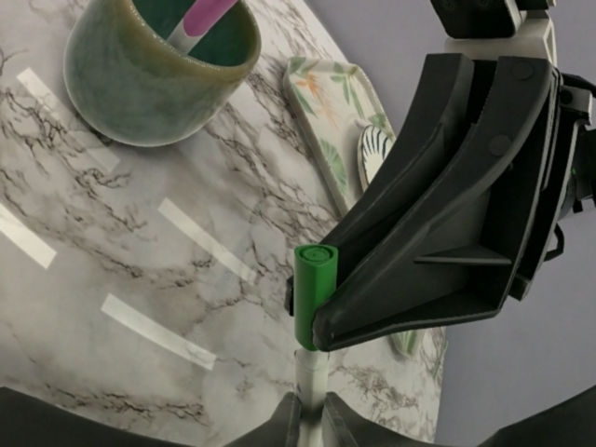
Q1. Find the depth of the green pen cap at (307, 281).
A1. 7.7 cm

Q2. What's the range from the camera to the surface at (463, 296)?
A2. 10.8 cm

Q3. The surface at (210, 136) is how far from the camera?
A3. 22.7 cm

Q4. What distance is the surface at (162, 133) from the camera at?
A4. 14.8 cm

Q5. Let me know the depth of the surface at (453, 319).
A5. 9.3 cm

